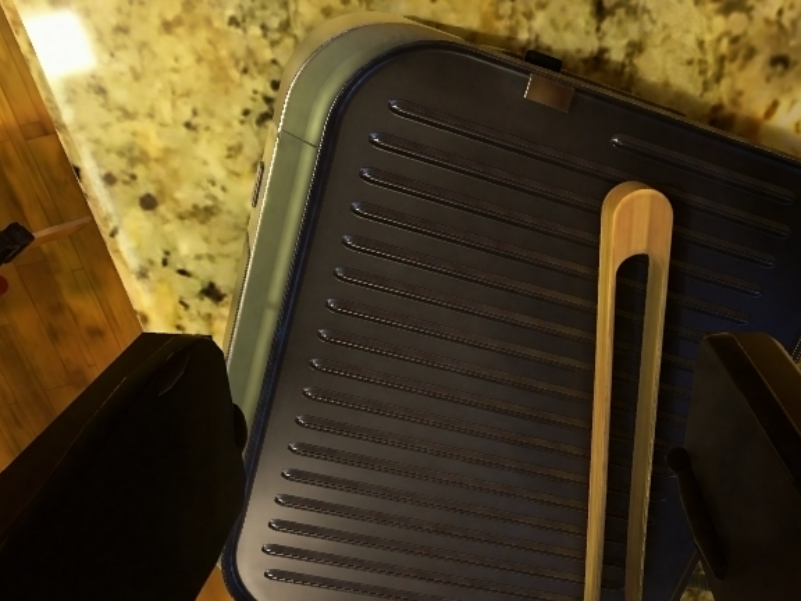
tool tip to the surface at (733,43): 33.5 centimeters.
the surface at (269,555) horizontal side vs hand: Left.
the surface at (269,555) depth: 32.3 centimeters.
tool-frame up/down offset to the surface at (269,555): Down by 20.6 centimeters.
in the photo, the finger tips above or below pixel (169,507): Above.
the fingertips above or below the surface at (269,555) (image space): Above.
